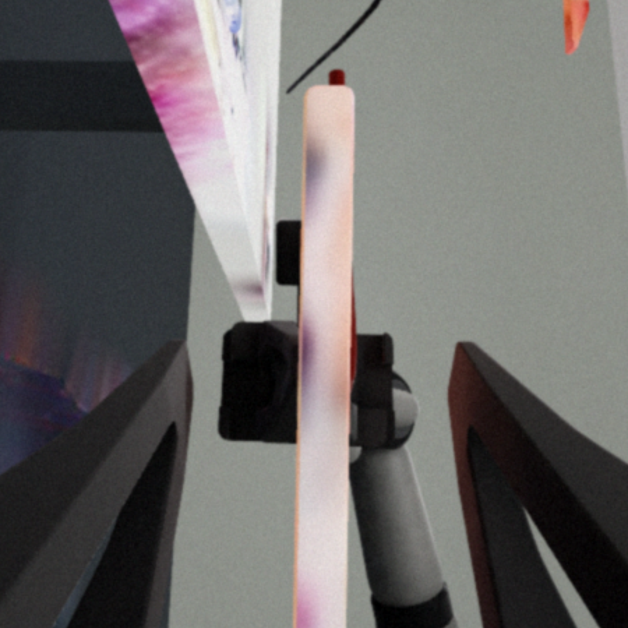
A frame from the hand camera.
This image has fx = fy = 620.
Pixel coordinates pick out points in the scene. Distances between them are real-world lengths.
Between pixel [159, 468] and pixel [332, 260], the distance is 4.5cm.
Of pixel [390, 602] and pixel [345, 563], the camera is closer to pixel [345, 563].
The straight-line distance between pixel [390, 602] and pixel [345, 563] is 44.6cm.
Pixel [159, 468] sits 10.4cm from the camera.
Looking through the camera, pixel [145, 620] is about 9.4cm away.
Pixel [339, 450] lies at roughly 10.6cm from the camera.
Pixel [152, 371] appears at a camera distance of 9.7cm.
